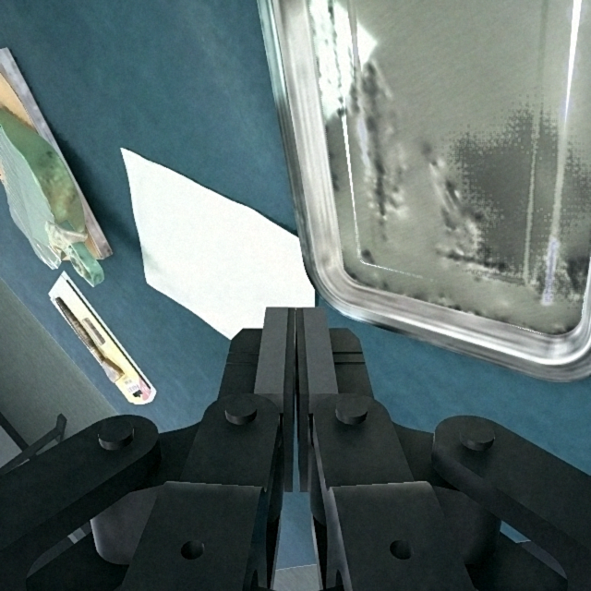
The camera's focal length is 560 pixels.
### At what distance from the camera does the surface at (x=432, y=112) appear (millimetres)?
274 mm

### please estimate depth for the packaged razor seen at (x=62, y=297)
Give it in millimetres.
737 mm

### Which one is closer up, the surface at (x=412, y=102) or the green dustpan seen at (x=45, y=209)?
the surface at (x=412, y=102)

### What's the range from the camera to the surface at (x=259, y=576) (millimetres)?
70 mm

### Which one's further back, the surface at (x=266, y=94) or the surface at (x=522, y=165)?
the surface at (x=266, y=94)

